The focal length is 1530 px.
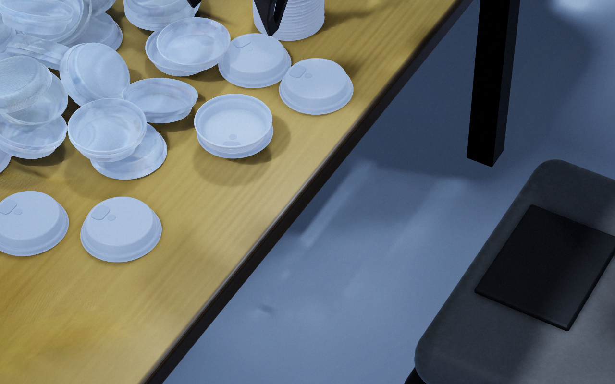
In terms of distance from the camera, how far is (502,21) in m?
2.449

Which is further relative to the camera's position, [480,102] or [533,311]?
[480,102]

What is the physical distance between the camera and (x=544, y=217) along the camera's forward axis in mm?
2318

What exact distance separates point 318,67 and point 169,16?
0.616ft

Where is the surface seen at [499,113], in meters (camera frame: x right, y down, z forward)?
(0.326, -0.134, 2.599)

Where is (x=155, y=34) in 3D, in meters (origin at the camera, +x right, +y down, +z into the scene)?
(-0.178, -0.184, 1.792)

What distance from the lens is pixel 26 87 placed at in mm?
1639

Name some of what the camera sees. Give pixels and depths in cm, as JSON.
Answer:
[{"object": "upturned white lid", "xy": [225, 123], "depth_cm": 167.8}]

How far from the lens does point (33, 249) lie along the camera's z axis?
1571mm

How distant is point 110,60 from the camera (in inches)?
67.58

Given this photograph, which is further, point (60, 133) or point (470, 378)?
point (470, 378)

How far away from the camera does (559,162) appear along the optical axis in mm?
2411

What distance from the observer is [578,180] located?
238.0 cm

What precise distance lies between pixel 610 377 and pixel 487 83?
63.0cm

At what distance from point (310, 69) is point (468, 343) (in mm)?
592

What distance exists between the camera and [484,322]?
218.7 cm

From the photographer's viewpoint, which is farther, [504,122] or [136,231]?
[504,122]

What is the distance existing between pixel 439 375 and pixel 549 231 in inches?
11.74
